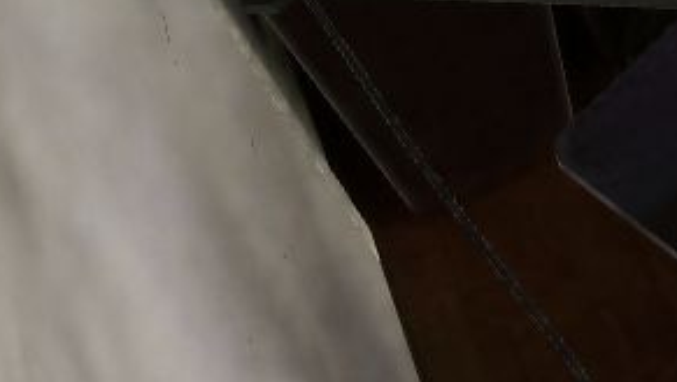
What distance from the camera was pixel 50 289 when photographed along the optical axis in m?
0.774

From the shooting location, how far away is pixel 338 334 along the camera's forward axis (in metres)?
1.549

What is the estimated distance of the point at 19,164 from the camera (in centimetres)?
80.5

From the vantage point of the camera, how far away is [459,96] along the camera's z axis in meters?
1.932

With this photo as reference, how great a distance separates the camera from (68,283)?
0.807 metres

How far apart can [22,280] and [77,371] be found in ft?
0.184

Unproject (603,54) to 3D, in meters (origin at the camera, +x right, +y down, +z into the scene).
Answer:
(0.353, -0.181, 2.156)

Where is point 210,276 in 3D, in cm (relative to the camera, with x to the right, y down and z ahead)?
(-8.9, 5.9, 112.0)

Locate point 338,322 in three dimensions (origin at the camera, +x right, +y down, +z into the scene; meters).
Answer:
(0.000, 0.127, 1.578)

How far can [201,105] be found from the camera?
1.340 m

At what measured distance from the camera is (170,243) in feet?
3.435

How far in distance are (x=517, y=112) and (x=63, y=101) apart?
1137 millimetres

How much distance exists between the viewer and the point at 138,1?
49.63 inches

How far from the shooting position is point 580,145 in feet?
3.888
